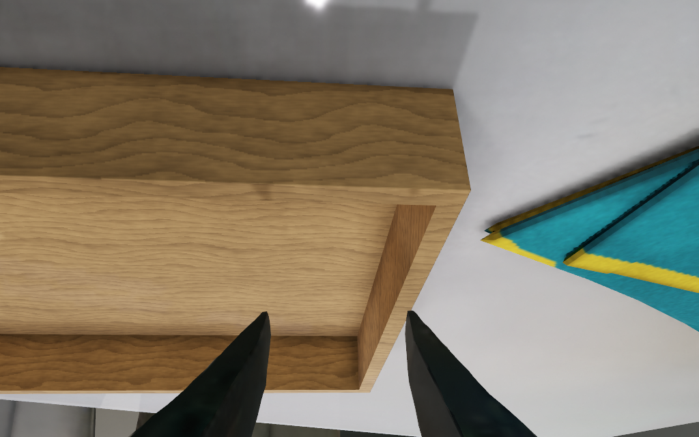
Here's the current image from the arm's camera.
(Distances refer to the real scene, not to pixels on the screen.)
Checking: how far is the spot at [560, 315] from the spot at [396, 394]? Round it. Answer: Straight line: 22 cm.
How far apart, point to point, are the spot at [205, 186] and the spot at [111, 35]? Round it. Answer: About 5 cm.
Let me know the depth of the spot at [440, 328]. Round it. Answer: Depth: 35 cm.
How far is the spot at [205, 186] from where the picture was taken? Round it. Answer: I'd say 14 cm.
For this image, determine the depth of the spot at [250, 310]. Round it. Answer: Estimated at 30 cm.
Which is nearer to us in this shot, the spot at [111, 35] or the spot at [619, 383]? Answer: The nearer one is the spot at [111, 35].
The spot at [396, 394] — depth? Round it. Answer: 51 cm or so.
